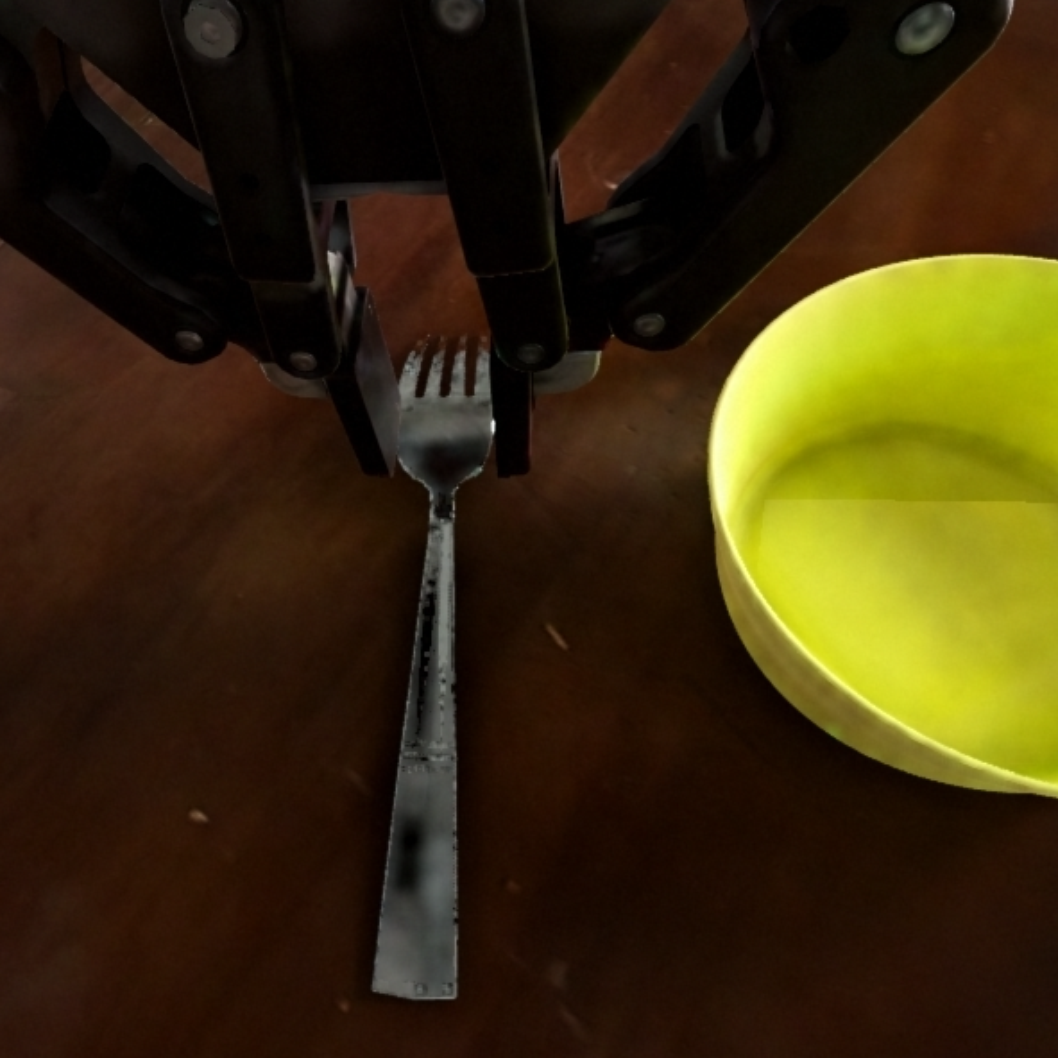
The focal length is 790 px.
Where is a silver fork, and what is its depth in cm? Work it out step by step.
Location: (425, 860)
Opposite edges: (420, 998), (447, 397)
Apparent size = sqrt((447 - 420)^2 + (998 - 397)^2) = 602 px
Real size: about 14.5 cm
Distance from the camera = focal length * real size / apparent size = 790 * 14.5 / 602 = 19.0 cm
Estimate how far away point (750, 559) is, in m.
0.20
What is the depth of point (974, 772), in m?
0.13
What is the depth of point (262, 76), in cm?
8.6
